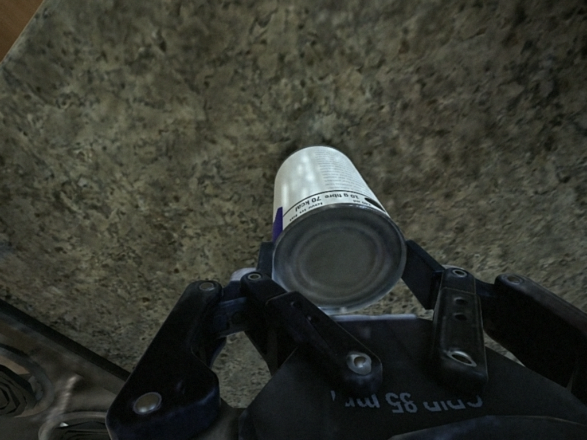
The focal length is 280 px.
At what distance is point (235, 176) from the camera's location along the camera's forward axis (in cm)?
26.7

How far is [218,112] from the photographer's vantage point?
0.239 meters

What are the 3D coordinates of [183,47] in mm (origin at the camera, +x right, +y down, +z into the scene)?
(-84, -132, 216)

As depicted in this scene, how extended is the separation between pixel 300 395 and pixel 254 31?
235mm

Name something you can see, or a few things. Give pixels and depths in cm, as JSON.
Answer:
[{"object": "soup can", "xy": [311, 224], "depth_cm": 14.4}]

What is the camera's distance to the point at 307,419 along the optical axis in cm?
6.2

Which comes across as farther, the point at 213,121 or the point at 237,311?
the point at 213,121

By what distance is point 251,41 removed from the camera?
0.214 meters

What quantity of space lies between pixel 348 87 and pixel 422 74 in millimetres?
59

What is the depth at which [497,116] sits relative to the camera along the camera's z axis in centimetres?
24.2

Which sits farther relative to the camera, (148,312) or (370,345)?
(148,312)

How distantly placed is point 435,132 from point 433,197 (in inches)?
2.51

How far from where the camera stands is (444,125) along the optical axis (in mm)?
245

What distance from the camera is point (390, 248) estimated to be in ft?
0.506

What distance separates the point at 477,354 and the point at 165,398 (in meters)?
0.076

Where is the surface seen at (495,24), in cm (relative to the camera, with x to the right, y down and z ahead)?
(15.1, -14.5, 21.0)

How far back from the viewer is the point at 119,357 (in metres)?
0.395

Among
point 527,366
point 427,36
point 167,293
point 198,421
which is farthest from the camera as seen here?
point 167,293
